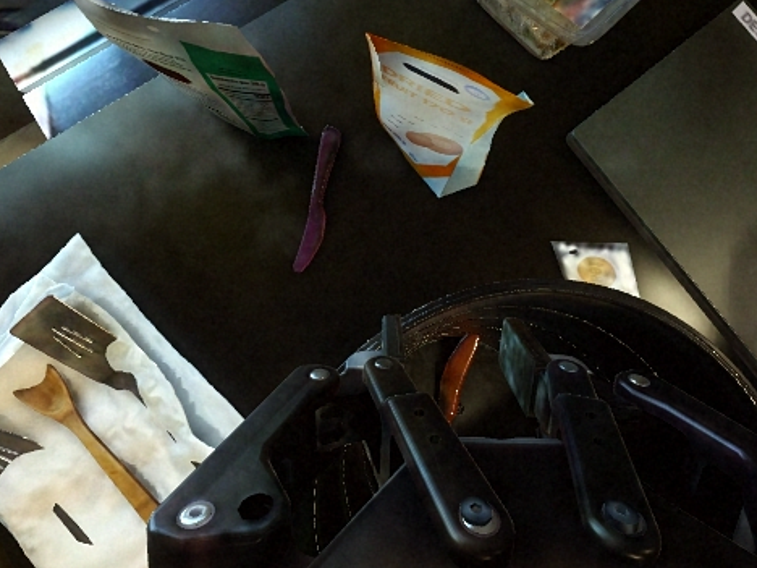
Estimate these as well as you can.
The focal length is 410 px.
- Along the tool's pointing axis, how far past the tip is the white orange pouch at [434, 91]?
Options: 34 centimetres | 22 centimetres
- 22 centimetres
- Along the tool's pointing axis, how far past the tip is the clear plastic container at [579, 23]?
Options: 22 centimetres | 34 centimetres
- 34 centimetres
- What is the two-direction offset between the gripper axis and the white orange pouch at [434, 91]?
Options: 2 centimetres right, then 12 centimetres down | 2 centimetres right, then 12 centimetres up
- 2 centimetres right, then 12 centimetres up
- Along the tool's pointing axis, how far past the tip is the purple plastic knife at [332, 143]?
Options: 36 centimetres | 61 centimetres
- 36 centimetres
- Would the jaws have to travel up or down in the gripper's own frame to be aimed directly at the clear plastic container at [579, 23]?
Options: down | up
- up
